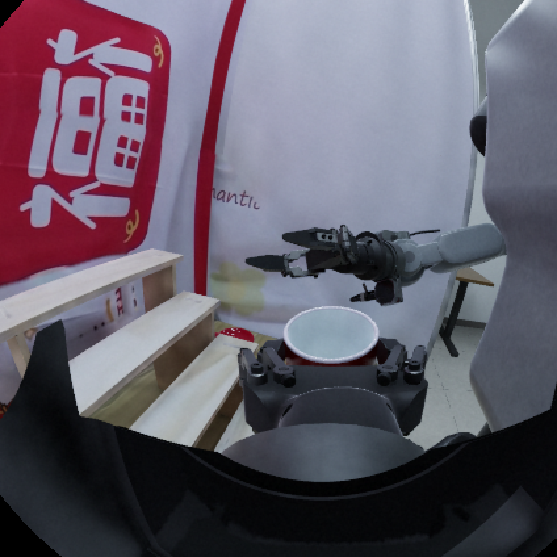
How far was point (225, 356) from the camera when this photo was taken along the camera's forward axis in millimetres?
355

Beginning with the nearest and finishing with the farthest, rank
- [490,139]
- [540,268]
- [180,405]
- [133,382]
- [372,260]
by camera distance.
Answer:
[540,268], [490,139], [180,405], [372,260], [133,382]

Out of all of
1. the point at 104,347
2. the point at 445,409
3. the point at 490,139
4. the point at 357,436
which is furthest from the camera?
the point at 445,409

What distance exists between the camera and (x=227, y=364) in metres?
0.339

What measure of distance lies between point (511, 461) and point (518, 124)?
0.744ft

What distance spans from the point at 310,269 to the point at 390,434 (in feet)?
1.070

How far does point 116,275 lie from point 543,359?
0.406 metres

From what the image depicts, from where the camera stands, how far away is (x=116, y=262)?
12.58 inches

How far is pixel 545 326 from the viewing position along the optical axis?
0.327 ft

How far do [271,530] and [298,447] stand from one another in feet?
0.105

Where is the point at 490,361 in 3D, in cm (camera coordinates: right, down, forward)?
(17.3, 7.4, 15.8)

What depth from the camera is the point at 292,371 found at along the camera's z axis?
0.122 metres

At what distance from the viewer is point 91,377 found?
0.189m

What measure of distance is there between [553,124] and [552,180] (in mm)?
37

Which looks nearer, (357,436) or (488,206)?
(357,436)

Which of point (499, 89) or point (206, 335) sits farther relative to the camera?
point (206, 335)

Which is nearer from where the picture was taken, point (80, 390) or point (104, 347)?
point (80, 390)

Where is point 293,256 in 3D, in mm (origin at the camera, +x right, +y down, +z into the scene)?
(22, -31, 371)

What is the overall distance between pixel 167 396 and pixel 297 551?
1.009 feet

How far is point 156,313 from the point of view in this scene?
325 mm

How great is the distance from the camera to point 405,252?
42.0cm

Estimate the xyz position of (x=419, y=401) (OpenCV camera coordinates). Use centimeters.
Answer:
(6.5, 6.0, 10.2)

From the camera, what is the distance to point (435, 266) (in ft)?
1.449
